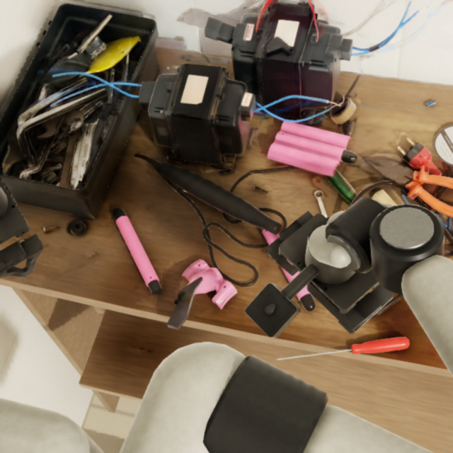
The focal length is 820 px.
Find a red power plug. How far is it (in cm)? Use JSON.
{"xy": [419, 150], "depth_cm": 119.6}
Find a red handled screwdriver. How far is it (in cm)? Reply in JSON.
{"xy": [369, 346], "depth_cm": 107.1}
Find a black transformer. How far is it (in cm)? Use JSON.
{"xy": [183, 99], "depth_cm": 116.2}
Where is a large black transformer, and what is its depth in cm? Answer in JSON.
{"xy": [320, 52], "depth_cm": 117.1}
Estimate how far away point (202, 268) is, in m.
1.149
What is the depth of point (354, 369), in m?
1.166
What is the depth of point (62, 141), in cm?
129.0
